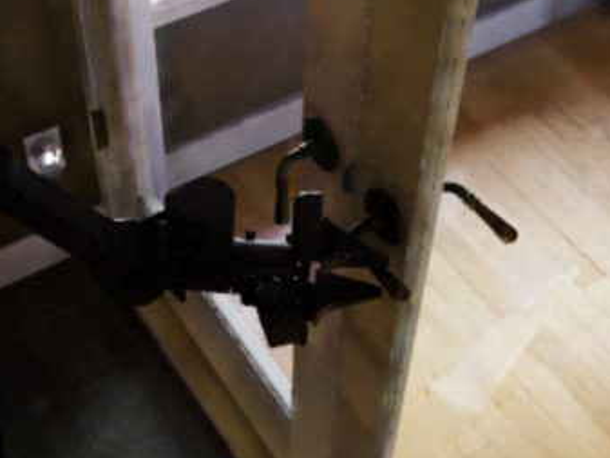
Operator: Please report the distance between the lens and the spot at pixel (109, 411). Give it in feet.
Robot: 7.0 ft.
Operator: Who is nearer to the camera, the spot at pixel (62, 156) or the spot at pixel (312, 147)?
Robot: The spot at pixel (312, 147).
Operator: how far is it the spot at pixel (413, 261) to the spot at pixel (62, 156)
Give it in feet.
Robot: 3.7 ft.
Operator: Along the viewing direction, how far away is the spot at pixel (207, 410)? Give it in feet.
Robot: 6.9 ft.
Operator: What distance is the spot at pixel (75, 272) from the camera at? Give it in feet.
Robot: 7.6 ft.
Operator: i need the depth for the spot at pixel (406, 225)
Give it in feet.
Robot: 3.9 ft.
